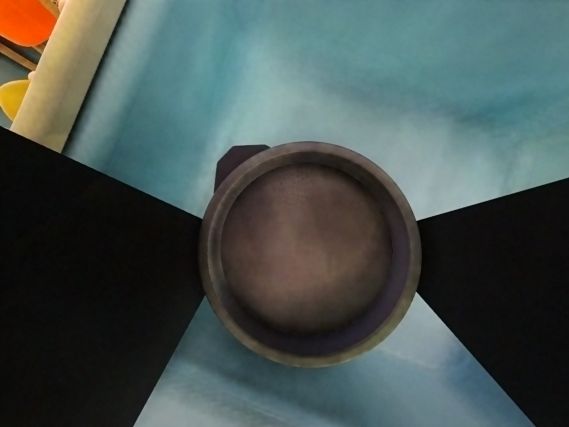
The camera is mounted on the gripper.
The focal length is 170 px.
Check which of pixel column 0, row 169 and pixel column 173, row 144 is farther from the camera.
pixel column 173, row 144
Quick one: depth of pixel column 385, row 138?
about 109 mm
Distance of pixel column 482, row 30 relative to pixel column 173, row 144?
about 150 mm
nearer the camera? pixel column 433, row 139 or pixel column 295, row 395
pixel column 295, row 395
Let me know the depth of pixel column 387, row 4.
about 77 mm
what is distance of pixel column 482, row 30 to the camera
about 74 mm
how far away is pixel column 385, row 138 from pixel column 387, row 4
about 60 mm
